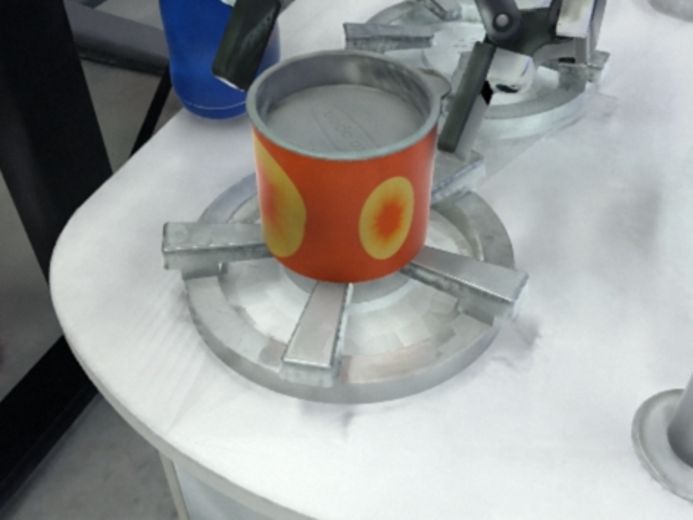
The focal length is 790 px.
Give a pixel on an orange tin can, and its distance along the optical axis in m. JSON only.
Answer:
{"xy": [308, 233], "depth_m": 0.269}

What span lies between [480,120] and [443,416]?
4.07 inches

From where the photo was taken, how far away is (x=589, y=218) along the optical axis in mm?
345

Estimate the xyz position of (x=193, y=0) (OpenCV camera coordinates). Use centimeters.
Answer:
(-6.8, -11.5, 35.3)

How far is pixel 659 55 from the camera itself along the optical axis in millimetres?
445

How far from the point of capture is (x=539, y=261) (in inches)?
12.82

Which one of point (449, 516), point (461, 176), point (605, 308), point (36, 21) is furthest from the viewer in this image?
point (36, 21)

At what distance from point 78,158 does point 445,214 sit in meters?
0.454

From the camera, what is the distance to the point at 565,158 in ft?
1.233

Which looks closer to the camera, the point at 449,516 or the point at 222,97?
the point at 449,516

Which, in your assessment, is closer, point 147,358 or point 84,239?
point 147,358

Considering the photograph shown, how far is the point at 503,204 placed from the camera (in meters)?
0.352

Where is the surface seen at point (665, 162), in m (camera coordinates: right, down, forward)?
(0.153, -0.047, 0.373)

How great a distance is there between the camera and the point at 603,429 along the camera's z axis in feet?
0.877

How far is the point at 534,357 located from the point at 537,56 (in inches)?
4.24

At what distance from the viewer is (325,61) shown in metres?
0.288

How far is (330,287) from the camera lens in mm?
282

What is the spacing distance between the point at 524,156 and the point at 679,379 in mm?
137
